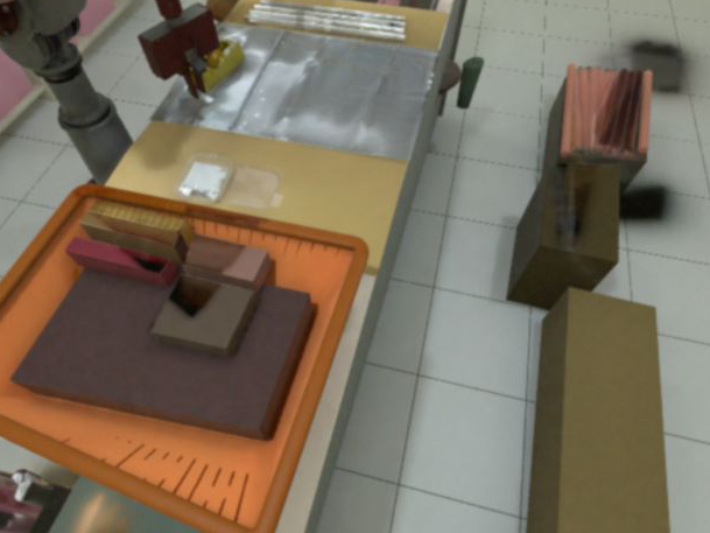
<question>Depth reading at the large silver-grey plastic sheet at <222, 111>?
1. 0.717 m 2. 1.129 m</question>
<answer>2</answer>
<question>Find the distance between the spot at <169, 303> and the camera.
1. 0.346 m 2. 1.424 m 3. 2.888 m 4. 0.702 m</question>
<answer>4</answer>
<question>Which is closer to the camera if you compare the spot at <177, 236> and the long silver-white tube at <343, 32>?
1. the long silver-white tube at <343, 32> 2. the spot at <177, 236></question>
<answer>2</answer>
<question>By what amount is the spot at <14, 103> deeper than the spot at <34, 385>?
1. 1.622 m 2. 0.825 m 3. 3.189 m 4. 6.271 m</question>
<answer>1</answer>
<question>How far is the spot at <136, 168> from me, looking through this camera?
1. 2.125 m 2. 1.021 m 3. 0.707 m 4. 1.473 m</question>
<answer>2</answer>
